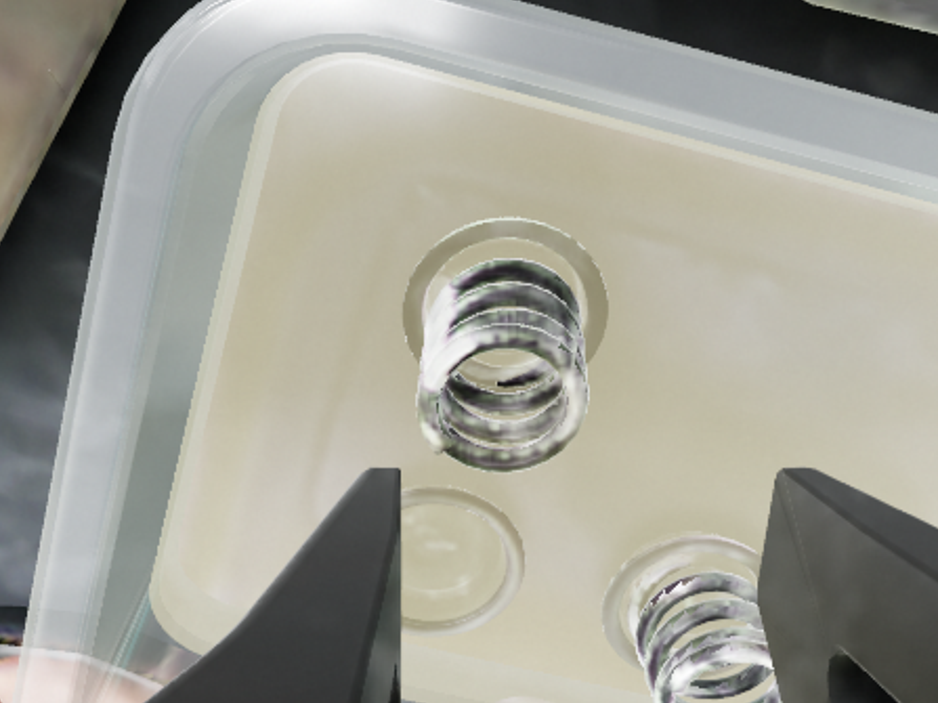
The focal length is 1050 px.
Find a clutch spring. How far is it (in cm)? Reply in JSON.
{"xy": [552, 328], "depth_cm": 11.4}
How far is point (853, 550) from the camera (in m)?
0.071
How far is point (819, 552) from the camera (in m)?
0.076
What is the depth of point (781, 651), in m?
0.084
